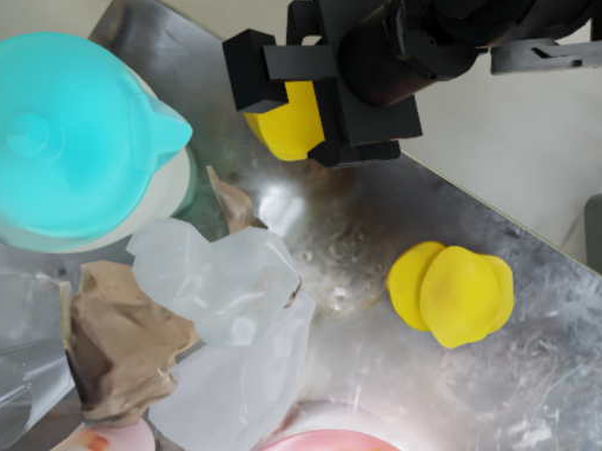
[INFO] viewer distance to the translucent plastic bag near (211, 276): 41 cm
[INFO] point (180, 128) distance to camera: 33 cm
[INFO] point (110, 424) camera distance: 44 cm
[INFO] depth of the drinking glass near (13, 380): 47 cm
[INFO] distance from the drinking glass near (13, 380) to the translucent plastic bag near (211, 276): 23 cm
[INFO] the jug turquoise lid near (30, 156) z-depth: 31 cm
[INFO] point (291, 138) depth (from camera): 43 cm
